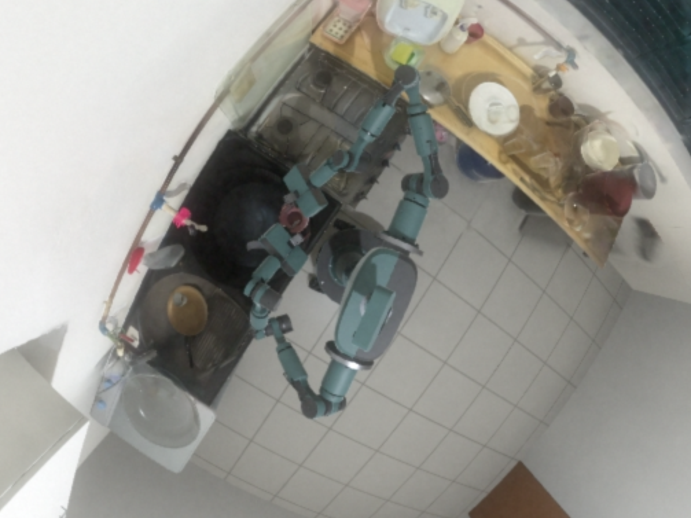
1. Based on this photo, what's the distance between the clear plastic bowl near [166, 400] and point [50, 272]? I need it in centimeters. Tell me briefly.
Roughly 100 centimetres.
2. Depth of the metal pot lid near [433, 87] from the viewer? I need it in centimeters. Answer in a sentence.
It's roughly 121 centimetres from the lens.
3. What distance separates the cream bowl near [610, 150] from the camera? I need it in centimeters. Tell me briefly.
Maybe 115 centimetres.
4. Judge whether the glass stove lid near [272, 50] lies more than 200 centimetres away from the camera. Write 1 for yes and 0 for no.
0
5. Could you check which is nearer to the camera, the clear plastic bowl near [166, 400] or point [235, 389]? Answer in a sentence.
That would be the clear plastic bowl near [166, 400].
6. Need the closer of point [456, 37] and point [458, 370] to the camera. Tell me briefly.
Point [456, 37], it seems.
7. Depth reading at point [168, 458]? I need it in centimeters. Tell me briefly.
Somewhere near 137 centimetres.
8. What is the distance between the camera and point [335, 30]? I need it in centimeters. Answer in a sentence.
That's 114 centimetres.
